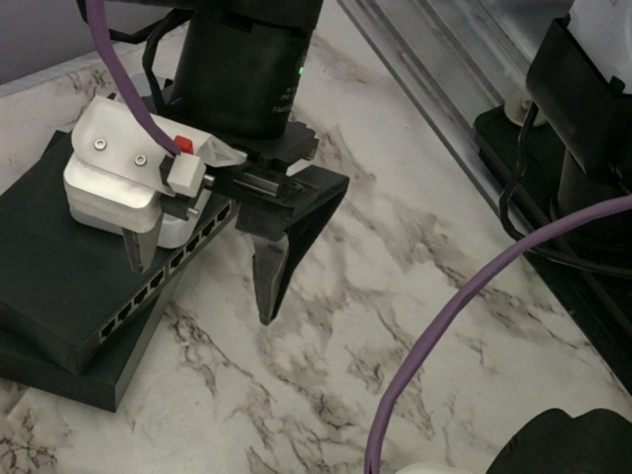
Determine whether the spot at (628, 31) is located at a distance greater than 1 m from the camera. Yes
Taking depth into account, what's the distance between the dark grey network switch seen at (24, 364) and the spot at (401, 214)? 0.25 m
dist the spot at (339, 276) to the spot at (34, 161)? 0.20 m
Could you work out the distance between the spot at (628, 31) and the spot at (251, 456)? 0.31 m
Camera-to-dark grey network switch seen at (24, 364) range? 1.37 m
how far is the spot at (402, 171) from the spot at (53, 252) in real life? 0.23 m
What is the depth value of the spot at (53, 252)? 1.38 m
